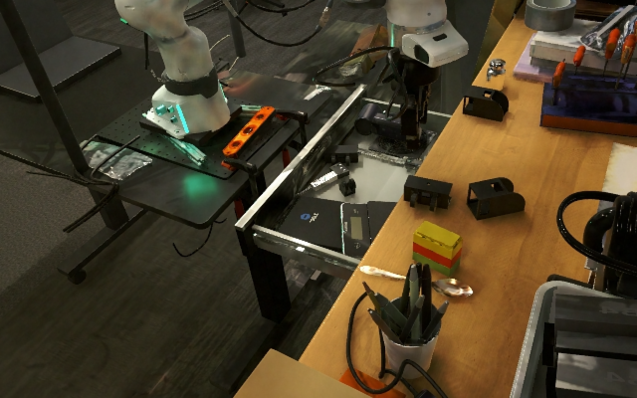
Question: Can you tell me which is farther away, the spot at pixel (194, 275) or the clear bag @ (121, 165)?
Answer: spot at pixel (194, 275)

Question: Which of the two, the box @ (586, 346) or the yellow red green toy bricks @ (441, 270), is further from the camera?
Answer: yellow red green toy bricks

Question: How far does the clear bag @ (121, 165) sit from the yellow red green toy bricks @ (441, 270), in m?
Answer: 0.86

Question: need distance the spot at pixel (29, 60) to the box @ (586, 346)
Use m.
Answer: 1.14

Question: How distant is the spot at pixel (6, 300) from the spot at pixel (194, 275), in m?
Answer: 0.73

Question: For this image, determine the depth of the spot at pixel (29, 60). Use m.
Answer: 1.14

Question: Estimate the camera's range to the spot at pixel (119, 147). Use m.
Answer: 1.39

